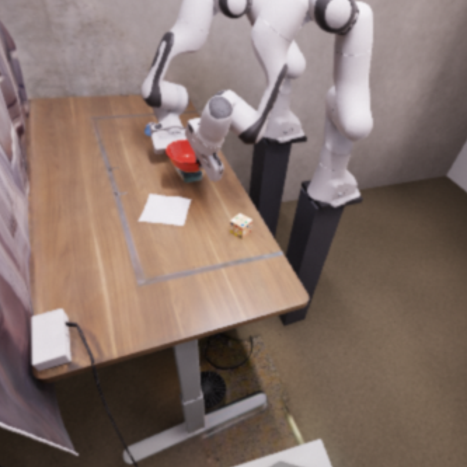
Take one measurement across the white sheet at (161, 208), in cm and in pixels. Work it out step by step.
True size ≈ 14.6 cm
Endpoints: (144, 207), (186, 211)
Size in pixels = √((186 - 144)² + (211 - 207)²) = 42 px
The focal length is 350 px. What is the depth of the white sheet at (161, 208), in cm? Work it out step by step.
Distance = focal length × true size / size in pixels = 350 × 14.6 / 42 = 121.7 cm
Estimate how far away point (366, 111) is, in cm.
108.8
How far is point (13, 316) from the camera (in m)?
0.76
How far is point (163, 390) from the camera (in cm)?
169.3
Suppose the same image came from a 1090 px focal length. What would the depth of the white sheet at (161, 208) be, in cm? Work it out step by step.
Distance = focal length × true size / size in pixels = 1090 × 14.6 / 42 = 378.9 cm
